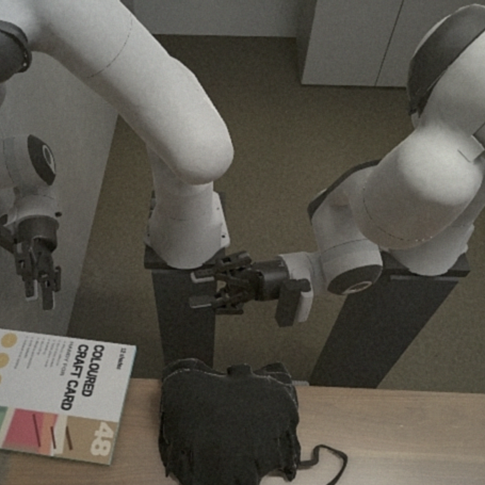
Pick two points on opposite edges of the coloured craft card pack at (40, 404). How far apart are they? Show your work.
True size: about 21.6 cm
Edges: (33, 454), (51, 335)
Size in the image = sqrt((51 - 33)^2 + (454 - 335)^2) = 120 px
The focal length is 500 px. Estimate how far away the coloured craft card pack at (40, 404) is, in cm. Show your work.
Distance = focal length * true size / size in the image = 500 * 21.6 / 120 = 90.0 cm
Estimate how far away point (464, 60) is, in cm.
48.6
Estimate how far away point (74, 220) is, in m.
1.980
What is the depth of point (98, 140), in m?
2.310
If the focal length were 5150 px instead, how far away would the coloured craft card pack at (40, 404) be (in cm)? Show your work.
Distance = focal length * true size / size in the image = 5150 * 21.6 / 120 = 927.0 cm
